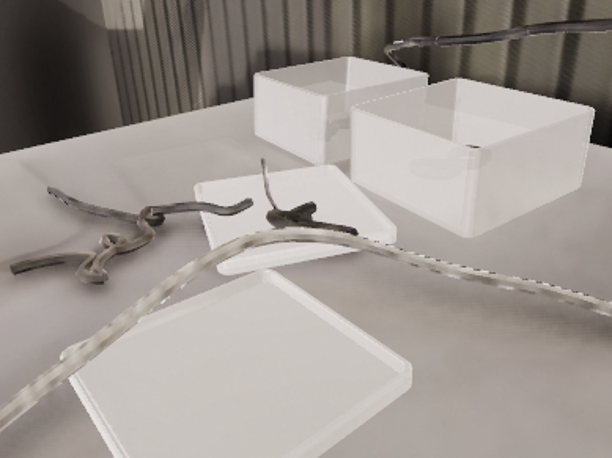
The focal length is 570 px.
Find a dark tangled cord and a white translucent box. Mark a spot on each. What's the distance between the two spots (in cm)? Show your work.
Dark tangled cord: at (95, 260), depth ≈ 15.7 cm
White translucent box: at (401, 151), depth ≈ 17.7 cm
Difference in the image plane ≈ 9.3 cm
Depth difference = 17.7 - 15.7 = 2.0 cm
Distance = sqrt(difference in the image plane^2 + depth difference^2) = sqrt(9.3^2 + 2.0^2) = 9.5 cm
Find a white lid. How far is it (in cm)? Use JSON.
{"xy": [217, 428], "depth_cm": 10.3}
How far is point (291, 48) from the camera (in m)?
0.397
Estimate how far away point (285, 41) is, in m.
0.400
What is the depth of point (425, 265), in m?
0.126
